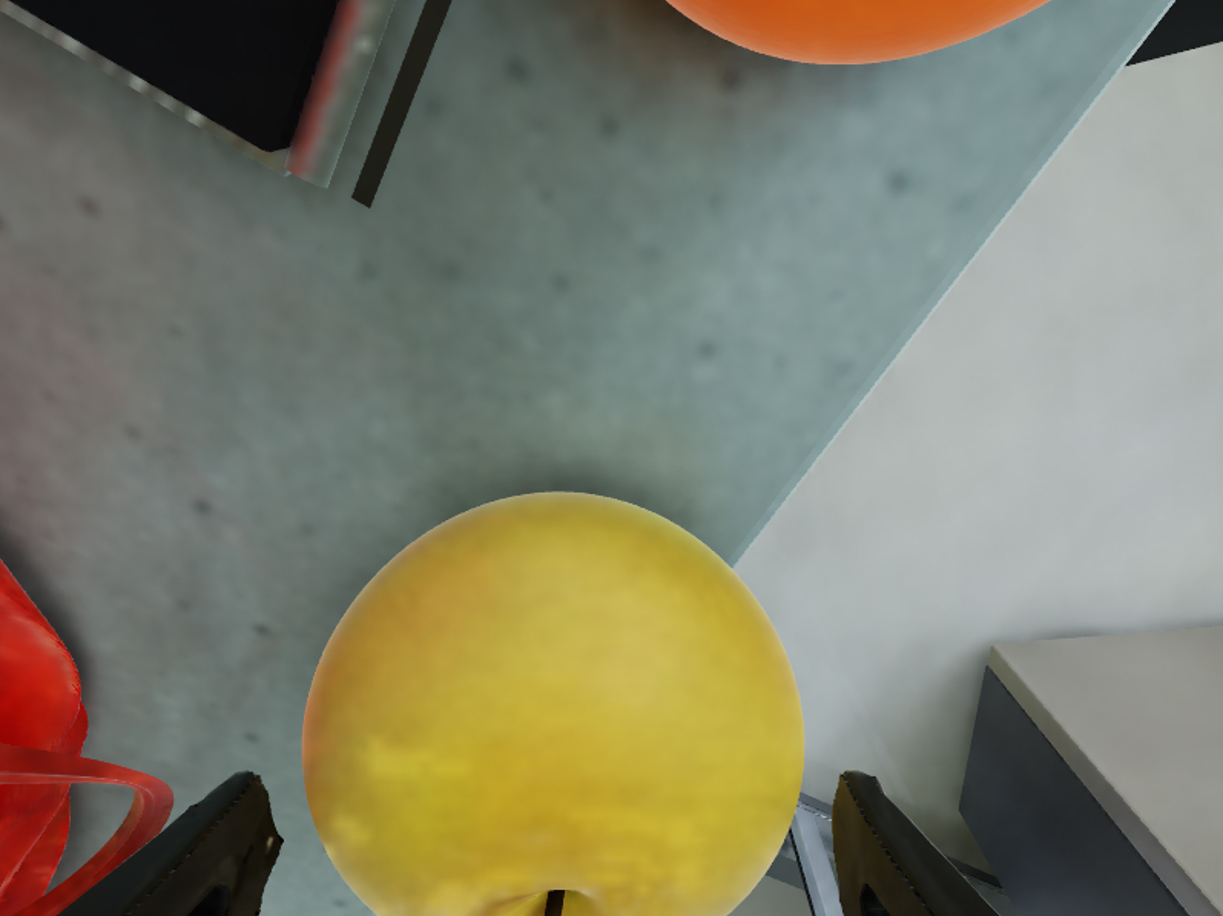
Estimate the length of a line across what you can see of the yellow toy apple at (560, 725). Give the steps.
True size ≈ 6.9 cm
Edges: (302, 725), (804, 725)
Apparent size = 804 − 302 = 502 px
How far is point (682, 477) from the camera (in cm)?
12.8
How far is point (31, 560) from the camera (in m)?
0.138
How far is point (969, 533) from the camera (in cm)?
102.9
